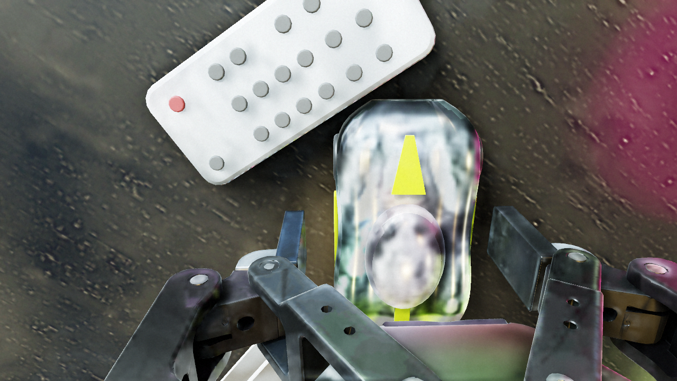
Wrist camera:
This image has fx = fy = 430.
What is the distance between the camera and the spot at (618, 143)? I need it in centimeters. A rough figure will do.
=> ~16 cm.
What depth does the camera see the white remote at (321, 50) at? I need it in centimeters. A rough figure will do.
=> ~14 cm.
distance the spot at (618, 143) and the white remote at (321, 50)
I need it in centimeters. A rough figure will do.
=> ~12 cm.
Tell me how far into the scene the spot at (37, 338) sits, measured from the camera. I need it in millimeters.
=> ~208 mm.
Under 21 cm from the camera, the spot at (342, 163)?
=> Yep.
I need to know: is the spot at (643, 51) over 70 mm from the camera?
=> Yep.
